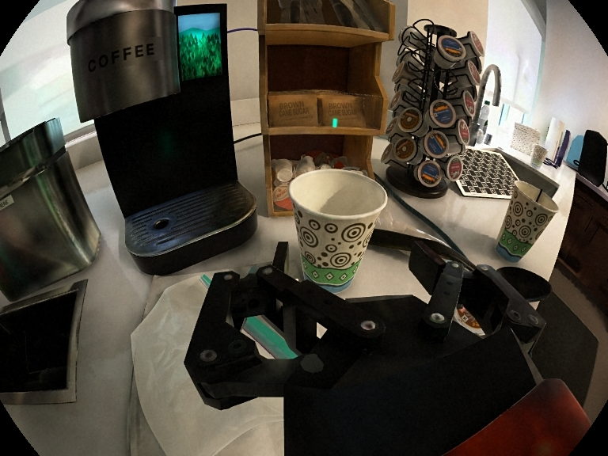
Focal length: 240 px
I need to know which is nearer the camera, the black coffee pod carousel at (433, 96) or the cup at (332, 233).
cup
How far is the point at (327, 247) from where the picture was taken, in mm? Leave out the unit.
202
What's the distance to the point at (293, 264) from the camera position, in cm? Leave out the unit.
28.9
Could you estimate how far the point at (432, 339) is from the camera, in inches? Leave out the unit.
2.7
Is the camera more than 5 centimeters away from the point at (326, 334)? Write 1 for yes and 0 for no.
1
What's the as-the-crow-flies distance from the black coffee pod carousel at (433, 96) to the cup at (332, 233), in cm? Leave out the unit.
38.4
